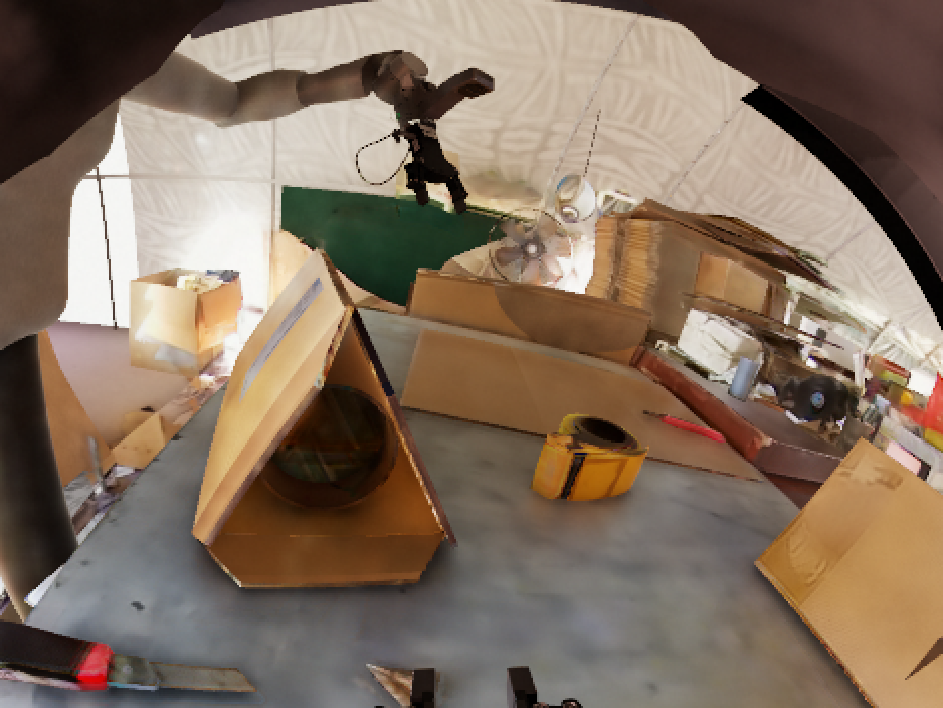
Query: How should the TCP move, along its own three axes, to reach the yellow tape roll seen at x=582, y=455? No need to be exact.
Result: Expressed in the hand's own frame, the displacement to the yellow tape roll seen at x=582, y=455 is 14 cm right, 3 cm up and 32 cm forward.
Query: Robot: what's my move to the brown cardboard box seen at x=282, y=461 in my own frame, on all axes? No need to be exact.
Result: I can touch the brown cardboard box seen at x=282, y=461 with my fingertips by moving 15 cm left, 4 cm up and 23 cm forward.
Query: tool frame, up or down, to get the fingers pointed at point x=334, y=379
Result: In the tool frame, the vertical direction toward point x=334, y=379 is up.
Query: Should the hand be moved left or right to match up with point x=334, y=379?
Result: In this image, point x=334, y=379 sits on the gripper's left.
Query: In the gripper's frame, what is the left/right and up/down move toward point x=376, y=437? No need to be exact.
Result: For a straight-on approach to point x=376, y=437, shift the end effector 7 cm left and 6 cm up.
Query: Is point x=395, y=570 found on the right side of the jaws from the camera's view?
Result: No
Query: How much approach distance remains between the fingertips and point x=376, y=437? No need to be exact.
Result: Counting only the direction the gripper points, point x=376, y=437 is ahead of the jaw tips by 25 cm.
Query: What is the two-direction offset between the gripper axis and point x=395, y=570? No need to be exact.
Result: The sideways and vertical offset from the gripper's axis to point x=395, y=570 is 5 cm left and 3 cm down.
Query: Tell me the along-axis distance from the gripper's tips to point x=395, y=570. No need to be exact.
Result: In the pointing direction, the distance still to close between the jaws and point x=395, y=570 is 17 cm.
